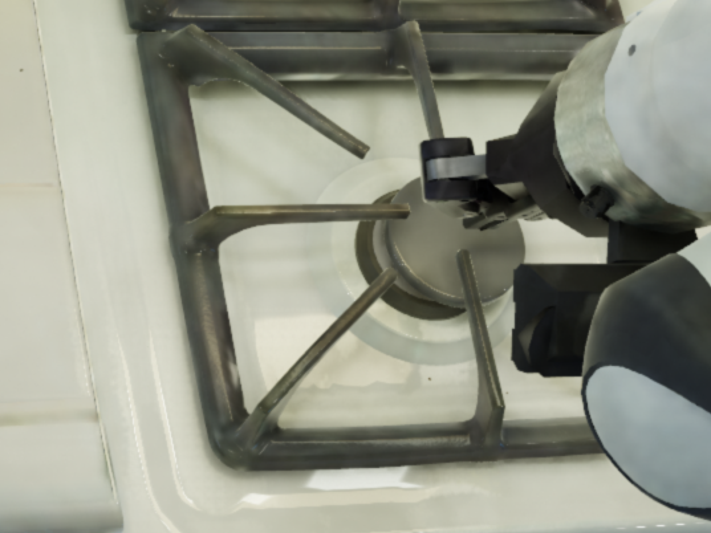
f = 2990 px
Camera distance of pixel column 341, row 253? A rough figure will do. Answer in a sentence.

The depth of pixel column 341, row 253 is 5 feet.

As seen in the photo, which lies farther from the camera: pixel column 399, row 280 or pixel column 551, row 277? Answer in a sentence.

When pixel column 399, row 280 and pixel column 551, row 277 are compared by camera distance, the farther is pixel column 399, row 280.

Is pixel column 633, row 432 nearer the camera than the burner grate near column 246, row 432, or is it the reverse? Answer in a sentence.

Comparing how far pixel column 633, row 432 and the burner grate near column 246, row 432 are from the camera, the nearer is pixel column 633, row 432.

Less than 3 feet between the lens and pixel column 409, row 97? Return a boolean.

false

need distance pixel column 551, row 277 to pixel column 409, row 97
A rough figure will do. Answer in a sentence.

The straight-line distance between pixel column 551, row 277 and pixel column 409, row 97 is 1 foot.

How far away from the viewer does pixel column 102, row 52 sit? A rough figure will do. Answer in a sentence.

Measured from the camera, pixel column 102, row 52 is 5 feet away.

